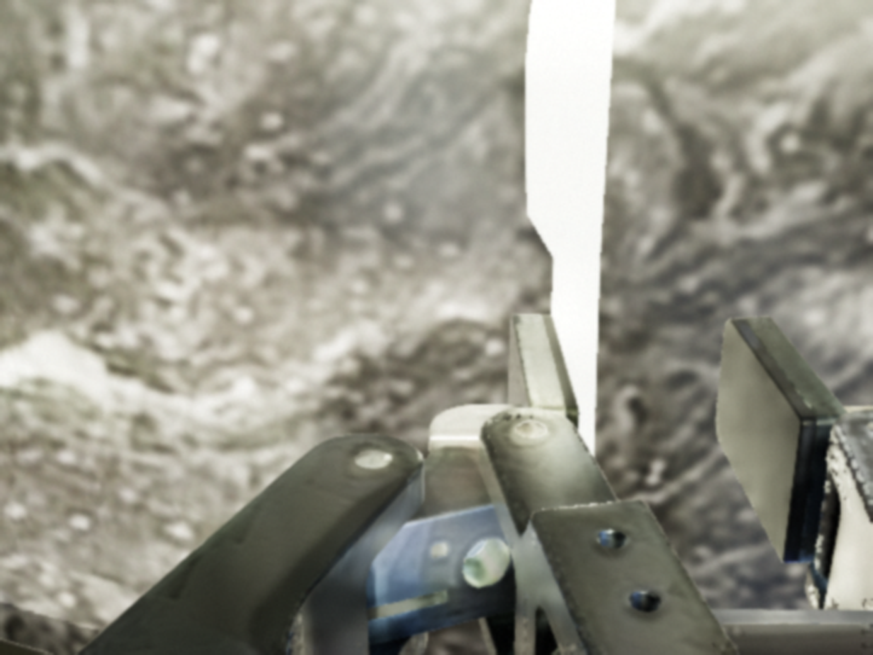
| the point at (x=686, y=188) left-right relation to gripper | right |
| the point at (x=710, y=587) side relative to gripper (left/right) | right |
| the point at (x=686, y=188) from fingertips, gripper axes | right by 1.7 cm; up by 1.9 cm; forward by 4.2 cm |
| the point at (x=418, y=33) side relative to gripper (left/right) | left |
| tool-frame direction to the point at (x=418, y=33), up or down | up |
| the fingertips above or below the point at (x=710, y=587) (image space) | above |
